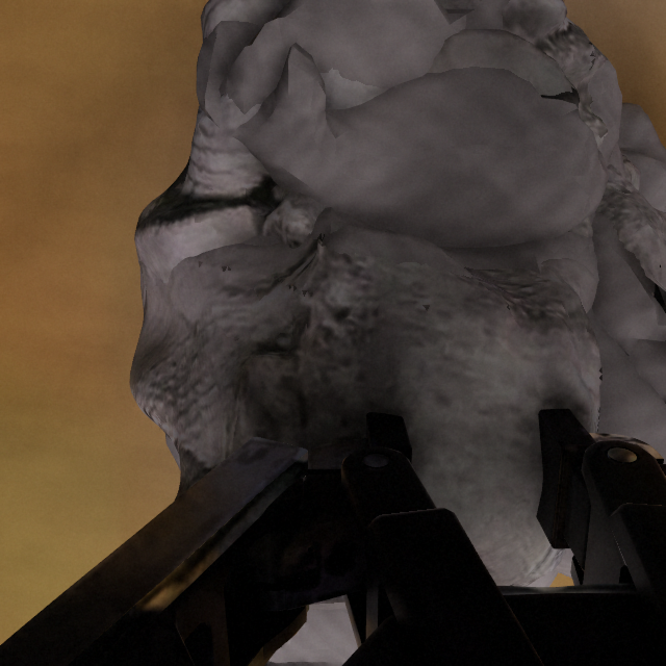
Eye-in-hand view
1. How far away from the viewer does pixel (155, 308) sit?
19.8 cm.
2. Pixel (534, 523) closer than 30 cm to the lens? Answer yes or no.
Yes.
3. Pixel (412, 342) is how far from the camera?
14.3 cm.
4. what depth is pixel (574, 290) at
17.2 cm.
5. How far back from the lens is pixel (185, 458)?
17.0 cm.
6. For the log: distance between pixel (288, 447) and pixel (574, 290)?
8.4 cm.
